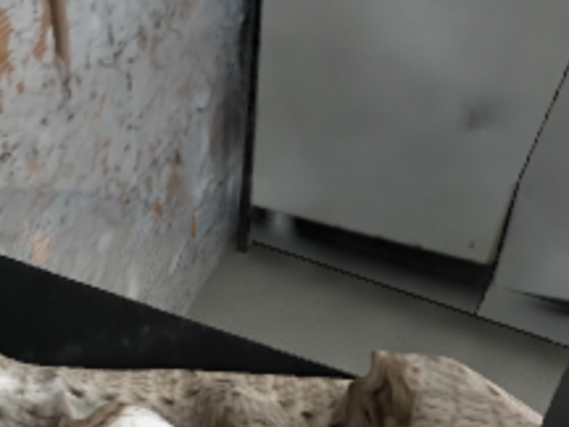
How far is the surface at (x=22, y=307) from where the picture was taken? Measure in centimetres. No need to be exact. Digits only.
36

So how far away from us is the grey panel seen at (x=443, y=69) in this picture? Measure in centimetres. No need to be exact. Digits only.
105

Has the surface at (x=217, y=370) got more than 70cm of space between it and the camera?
no

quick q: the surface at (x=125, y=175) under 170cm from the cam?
yes

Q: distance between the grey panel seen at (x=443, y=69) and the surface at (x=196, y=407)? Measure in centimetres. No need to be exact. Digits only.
82

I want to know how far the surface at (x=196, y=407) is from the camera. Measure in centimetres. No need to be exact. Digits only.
31

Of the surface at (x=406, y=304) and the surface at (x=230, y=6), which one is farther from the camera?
surface at (x=406, y=304)

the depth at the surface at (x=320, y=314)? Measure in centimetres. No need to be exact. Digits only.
135

